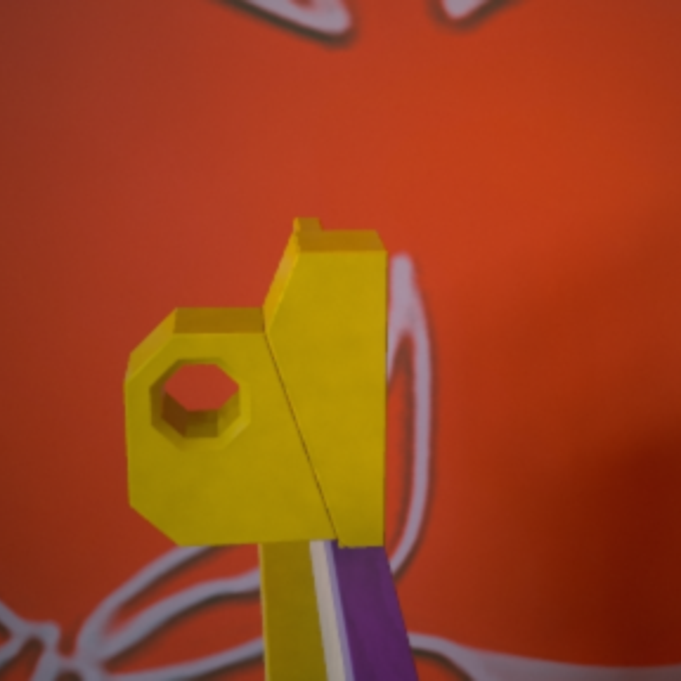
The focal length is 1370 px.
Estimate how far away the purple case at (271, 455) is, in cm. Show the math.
Actual span ≈ 3.2 cm
Edge pixels: (127, 466), (384, 447)
Span in pixels = √((384 - 127)² + (466 - 447)²) = 258 px
Depth = focal length · actual span / span in pixels = 1370 · 3.2 / 258 = 17.0 cm
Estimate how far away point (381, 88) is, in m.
0.357
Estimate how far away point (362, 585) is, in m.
0.167
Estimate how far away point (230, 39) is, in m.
0.349
